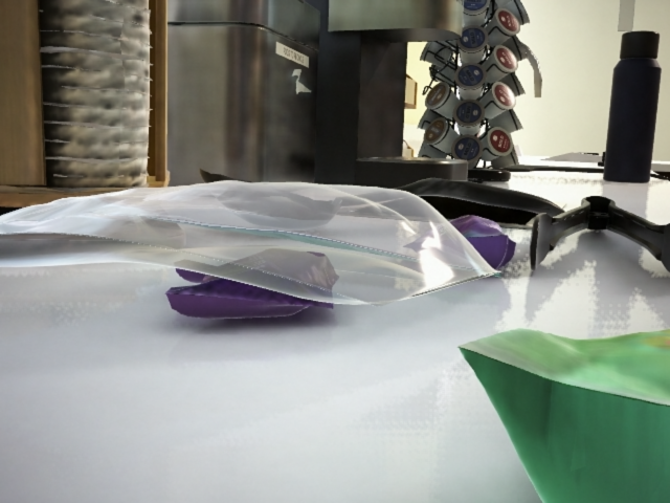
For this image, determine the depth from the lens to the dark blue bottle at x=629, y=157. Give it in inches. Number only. 51.3
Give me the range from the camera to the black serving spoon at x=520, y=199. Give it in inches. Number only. 20.9
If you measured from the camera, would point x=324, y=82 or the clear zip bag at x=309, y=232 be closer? clear zip bag at x=309, y=232
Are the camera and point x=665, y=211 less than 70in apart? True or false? true
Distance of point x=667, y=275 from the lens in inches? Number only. 14.1
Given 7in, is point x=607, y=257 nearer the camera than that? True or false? false
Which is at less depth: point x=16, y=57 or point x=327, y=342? point x=327, y=342
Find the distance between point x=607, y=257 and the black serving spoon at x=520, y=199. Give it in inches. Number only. 5.0
